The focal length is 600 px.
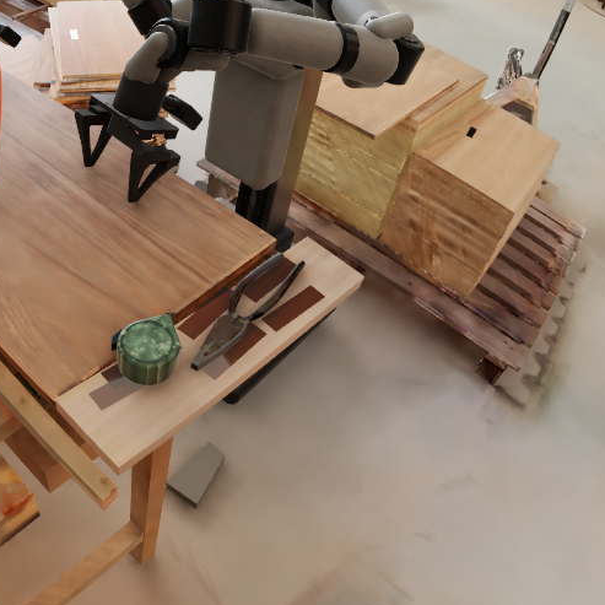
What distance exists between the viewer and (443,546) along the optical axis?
1.38 m

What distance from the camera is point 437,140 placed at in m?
1.76

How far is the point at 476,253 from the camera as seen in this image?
1.72 metres

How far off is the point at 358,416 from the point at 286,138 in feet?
2.48

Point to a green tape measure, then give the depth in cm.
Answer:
[138, 349], 52.0 cm

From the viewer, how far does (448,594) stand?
1.30 metres

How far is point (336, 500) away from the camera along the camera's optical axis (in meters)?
1.40

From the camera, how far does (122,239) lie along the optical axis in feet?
2.16

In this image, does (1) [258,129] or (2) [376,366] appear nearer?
(1) [258,129]

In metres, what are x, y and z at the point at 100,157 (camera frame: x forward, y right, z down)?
(0.755, -0.266, -0.195)

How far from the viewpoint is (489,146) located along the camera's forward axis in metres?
1.82

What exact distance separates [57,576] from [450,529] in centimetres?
93.6

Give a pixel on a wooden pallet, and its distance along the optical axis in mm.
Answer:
(556, 236), 2232 mm

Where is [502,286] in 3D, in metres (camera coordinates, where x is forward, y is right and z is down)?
(1.913, 0.658, -0.050)

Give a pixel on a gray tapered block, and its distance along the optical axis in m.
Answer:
(204,469), 1.333 m

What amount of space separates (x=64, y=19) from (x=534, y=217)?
1.88 meters

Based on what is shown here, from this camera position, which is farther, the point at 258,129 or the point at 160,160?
the point at 258,129

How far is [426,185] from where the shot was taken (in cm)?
170.6

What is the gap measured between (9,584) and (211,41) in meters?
1.12

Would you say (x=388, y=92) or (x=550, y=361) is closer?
(x=388, y=92)
